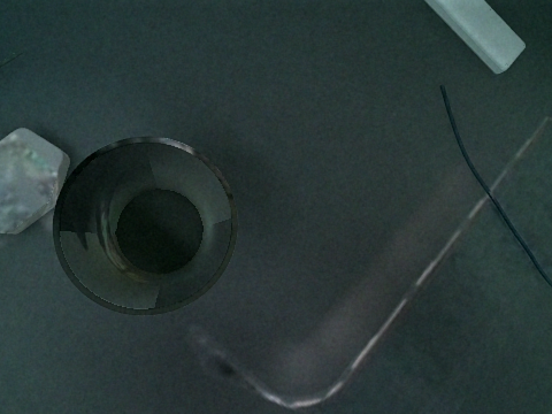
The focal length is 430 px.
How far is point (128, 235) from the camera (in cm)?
62.7
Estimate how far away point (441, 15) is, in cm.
75.1
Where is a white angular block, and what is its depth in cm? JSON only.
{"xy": [41, 165], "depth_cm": 57.8}
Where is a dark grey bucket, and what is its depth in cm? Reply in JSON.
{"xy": [133, 193], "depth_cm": 61.8}
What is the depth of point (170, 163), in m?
0.502
